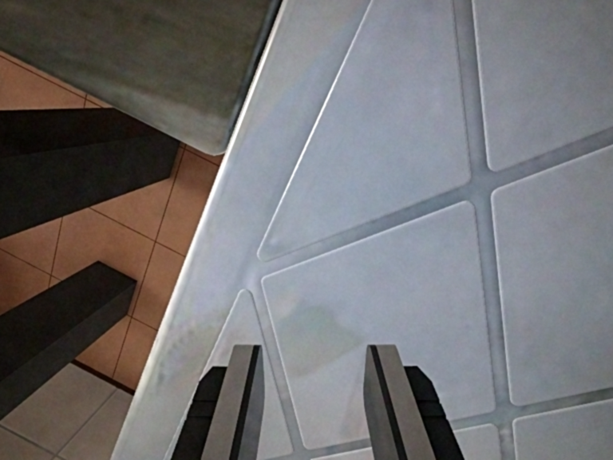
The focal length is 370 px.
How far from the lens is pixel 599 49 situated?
0.435ft

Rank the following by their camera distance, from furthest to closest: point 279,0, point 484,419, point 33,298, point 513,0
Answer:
point 33,298
point 484,419
point 279,0
point 513,0

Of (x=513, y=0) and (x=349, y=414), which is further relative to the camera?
(x=349, y=414)

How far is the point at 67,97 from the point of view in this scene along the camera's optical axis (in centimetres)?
100.7

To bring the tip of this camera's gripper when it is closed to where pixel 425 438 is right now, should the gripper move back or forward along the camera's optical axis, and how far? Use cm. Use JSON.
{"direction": "back", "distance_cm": 2.5}

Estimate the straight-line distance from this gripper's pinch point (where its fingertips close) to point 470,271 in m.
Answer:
0.101

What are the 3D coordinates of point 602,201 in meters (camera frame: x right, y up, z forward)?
(0.116, 0.011, 0.146)

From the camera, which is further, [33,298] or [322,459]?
[33,298]

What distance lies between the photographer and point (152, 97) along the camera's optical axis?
17.6 centimetres

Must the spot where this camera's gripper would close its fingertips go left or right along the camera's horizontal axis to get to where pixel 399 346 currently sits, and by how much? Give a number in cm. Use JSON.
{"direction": "right", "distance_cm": 4.3}

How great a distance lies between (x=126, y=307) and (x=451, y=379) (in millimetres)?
1192

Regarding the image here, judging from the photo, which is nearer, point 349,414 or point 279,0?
point 279,0

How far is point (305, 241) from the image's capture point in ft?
0.576

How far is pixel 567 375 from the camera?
168 mm

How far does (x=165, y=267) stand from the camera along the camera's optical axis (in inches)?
44.30

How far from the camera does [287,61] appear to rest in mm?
155

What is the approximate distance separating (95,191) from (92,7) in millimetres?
656

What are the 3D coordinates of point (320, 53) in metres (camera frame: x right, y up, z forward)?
(0.006, 0.072, 0.152)

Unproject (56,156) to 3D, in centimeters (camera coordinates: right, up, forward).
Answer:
(-40.1, 11.8, 59.9)

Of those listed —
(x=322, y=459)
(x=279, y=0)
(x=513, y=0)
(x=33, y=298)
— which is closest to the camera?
(x=513, y=0)

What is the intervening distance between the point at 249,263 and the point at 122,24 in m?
0.123

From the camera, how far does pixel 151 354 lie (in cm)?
21.6

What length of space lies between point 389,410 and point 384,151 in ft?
0.355

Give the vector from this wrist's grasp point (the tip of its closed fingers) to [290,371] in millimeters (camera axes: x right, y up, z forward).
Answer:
(-10, -35, 103)

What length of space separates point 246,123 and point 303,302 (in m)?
0.089

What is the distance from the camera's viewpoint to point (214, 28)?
0.529ft

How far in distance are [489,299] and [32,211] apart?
0.689 metres
